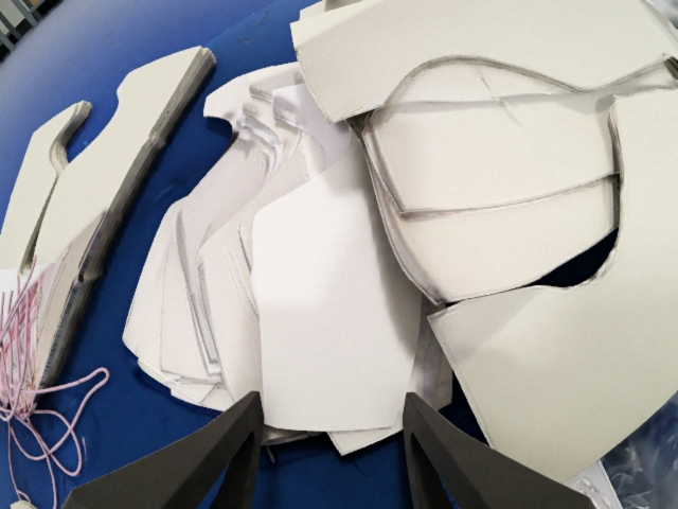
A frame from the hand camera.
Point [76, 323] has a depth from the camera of 17 cm.
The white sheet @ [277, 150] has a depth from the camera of 16 cm.
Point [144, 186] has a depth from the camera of 20 cm.
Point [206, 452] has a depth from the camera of 6 cm.
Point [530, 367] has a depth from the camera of 9 cm.
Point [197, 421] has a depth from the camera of 14 cm.
